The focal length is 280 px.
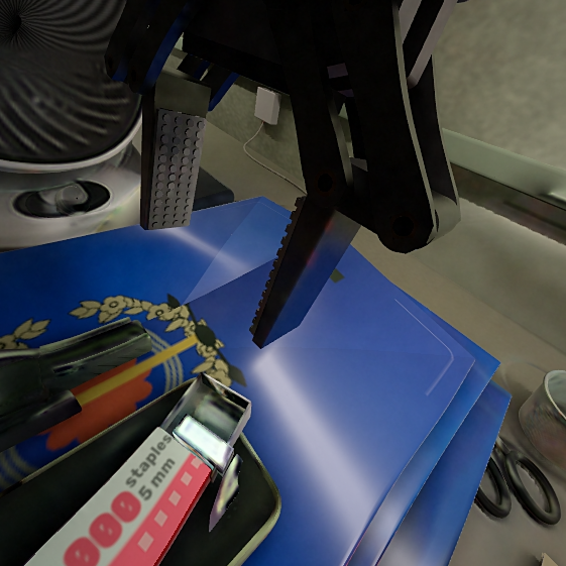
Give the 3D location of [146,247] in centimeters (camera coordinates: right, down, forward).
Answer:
(-11.9, -3.4, 25.2)

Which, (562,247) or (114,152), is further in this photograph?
(562,247)

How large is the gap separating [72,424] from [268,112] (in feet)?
2.795

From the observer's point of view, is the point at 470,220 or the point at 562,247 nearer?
the point at 562,247

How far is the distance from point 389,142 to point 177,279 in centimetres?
20.9

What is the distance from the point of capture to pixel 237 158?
688 mm

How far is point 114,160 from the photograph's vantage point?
1.155ft

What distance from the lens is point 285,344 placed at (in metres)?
0.189

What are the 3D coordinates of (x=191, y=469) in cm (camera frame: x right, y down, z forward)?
(-3.6, 7.3, 11.9)

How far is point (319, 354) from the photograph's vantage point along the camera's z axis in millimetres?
188

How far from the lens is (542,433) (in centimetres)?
24.2

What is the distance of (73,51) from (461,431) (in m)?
0.420

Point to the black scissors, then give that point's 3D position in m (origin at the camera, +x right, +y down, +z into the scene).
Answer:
(507, 454), at (0.191, 0.142, 0.239)

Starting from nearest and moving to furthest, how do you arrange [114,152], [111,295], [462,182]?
1. [111,295]
2. [114,152]
3. [462,182]

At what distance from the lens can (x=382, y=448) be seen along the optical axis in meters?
0.159

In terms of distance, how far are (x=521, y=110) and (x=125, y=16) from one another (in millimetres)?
529

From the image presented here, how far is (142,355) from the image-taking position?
0.177 metres

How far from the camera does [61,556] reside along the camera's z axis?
0.325ft
